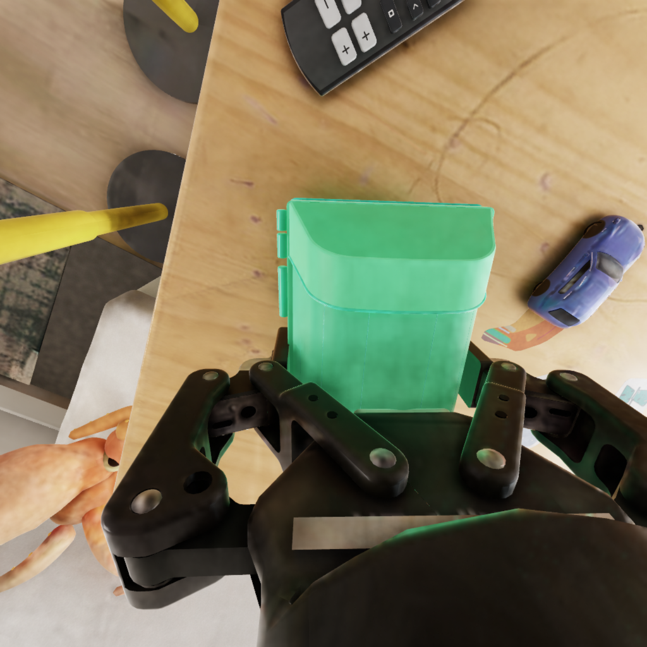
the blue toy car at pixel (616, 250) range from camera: 18 cm
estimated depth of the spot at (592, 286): 19 cm
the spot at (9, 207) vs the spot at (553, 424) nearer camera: the spot at (553, 424)
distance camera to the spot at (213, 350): 22 cm
